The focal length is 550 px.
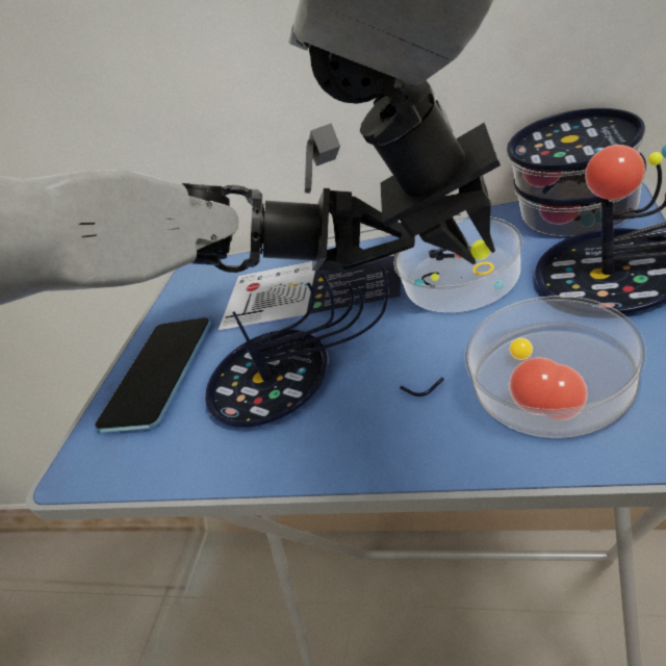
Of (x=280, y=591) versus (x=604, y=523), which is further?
(x=280, y=591)

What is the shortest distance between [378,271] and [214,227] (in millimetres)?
195

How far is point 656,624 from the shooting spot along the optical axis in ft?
3.076

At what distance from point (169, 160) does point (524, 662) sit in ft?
3.238

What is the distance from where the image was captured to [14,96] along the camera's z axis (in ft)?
2.275

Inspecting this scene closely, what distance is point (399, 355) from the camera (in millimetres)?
507

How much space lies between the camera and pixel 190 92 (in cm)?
65.3

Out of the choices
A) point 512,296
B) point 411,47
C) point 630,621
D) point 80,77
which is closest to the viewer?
point 411,47

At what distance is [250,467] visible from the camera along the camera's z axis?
45.8cm

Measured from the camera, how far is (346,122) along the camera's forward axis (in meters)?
0.646

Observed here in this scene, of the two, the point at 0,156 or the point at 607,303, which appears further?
the point at 0,156

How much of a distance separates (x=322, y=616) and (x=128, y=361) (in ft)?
2.476

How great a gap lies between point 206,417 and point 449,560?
2.627 ft

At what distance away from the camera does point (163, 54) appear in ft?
2.064

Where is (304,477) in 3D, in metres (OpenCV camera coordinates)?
(-0.022, 0.113, 0.434)

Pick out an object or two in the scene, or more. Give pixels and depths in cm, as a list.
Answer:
- solar system model (624, 260): 50.8 cm
- black smartphone (151, 376): 58.4 cm

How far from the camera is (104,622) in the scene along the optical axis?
4.126 ft

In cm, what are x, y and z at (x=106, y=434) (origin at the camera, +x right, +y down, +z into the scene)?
(-22.4, 10.0, 54.8)
